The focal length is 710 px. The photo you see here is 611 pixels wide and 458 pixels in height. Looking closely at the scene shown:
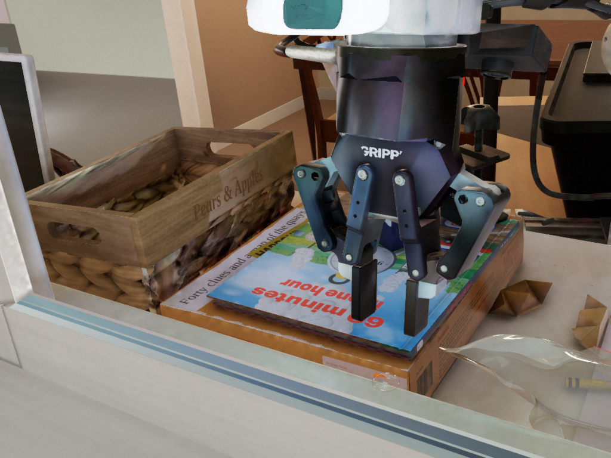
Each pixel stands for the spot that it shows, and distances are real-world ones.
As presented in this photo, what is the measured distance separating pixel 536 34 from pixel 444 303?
0.242 meters

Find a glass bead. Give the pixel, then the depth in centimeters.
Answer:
[393, 381], 47.7 centimeters

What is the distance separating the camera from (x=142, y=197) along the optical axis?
0.898 metres

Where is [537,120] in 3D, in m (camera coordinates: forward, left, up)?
(1.188, -0.386, 0.180)

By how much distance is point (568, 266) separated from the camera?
2.481 feet

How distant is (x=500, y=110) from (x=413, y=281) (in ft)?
5.623

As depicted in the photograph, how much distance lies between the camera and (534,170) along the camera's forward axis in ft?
4.186

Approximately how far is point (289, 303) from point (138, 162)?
1.186 feet

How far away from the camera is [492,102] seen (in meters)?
1.361

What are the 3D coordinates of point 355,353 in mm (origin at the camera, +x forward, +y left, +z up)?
(559, -39, -97)

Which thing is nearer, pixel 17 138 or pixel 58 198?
pixel 58 198

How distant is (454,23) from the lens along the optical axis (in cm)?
37.3

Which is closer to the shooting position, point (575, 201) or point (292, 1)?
point (292, 1)

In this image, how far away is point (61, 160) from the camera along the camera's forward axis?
1.784 m

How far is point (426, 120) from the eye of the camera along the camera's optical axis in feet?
1.283

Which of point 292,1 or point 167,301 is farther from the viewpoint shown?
point 167,301

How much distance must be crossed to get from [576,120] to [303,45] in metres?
0.803

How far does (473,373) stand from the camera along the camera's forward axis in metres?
0.608
